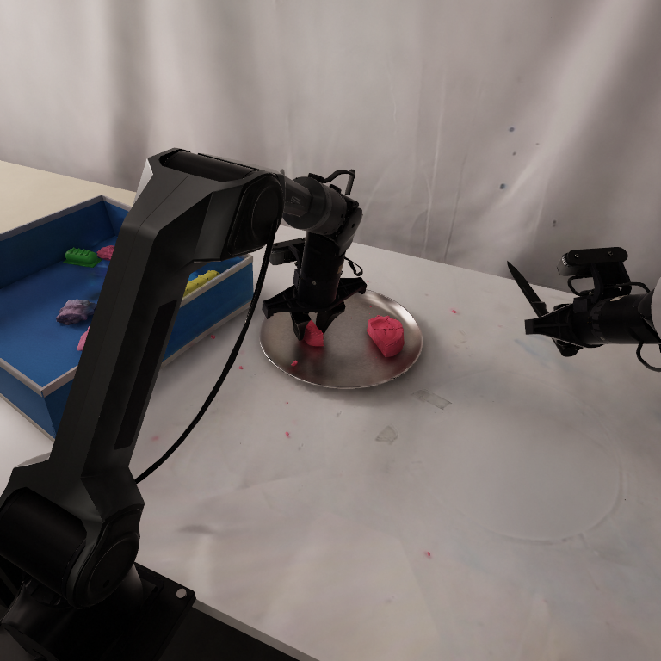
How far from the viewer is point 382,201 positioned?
1.087 metres

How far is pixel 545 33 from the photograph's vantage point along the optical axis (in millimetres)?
834

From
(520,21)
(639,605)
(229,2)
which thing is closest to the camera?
(639,605)

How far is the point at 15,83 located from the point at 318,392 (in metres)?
1.242

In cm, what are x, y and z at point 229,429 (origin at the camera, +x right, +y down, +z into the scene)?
(-13.3, 13.1, 66.4)

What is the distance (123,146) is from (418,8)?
0.793m

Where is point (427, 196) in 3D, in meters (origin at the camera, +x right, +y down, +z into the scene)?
(0.201, -0.277, 1.043)

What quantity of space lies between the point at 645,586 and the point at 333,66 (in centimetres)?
96.6

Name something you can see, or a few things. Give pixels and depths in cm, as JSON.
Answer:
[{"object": "black knife", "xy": [518, 278], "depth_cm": 83.4}, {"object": "green mould", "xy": [82, 258], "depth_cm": 95.1}]

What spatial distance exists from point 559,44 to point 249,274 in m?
0.642

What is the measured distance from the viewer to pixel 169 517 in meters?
0.563

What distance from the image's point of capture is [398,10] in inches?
35.31

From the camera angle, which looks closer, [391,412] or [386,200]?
[391,412]

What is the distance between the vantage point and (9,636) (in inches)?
16.92

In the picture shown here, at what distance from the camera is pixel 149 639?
453mm

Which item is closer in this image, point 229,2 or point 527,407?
point 527,407

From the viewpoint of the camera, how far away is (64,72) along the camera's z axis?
1238mm

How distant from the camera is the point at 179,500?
1.904 feet
